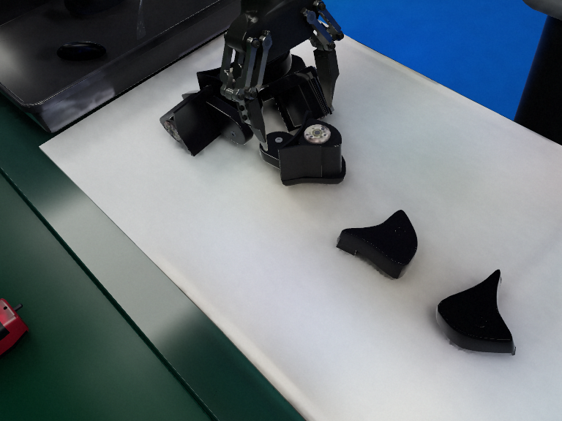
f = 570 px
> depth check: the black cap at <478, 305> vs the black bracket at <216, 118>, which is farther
black bracket
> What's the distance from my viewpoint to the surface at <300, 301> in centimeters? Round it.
51
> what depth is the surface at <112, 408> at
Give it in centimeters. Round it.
48
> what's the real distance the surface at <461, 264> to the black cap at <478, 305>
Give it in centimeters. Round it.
7
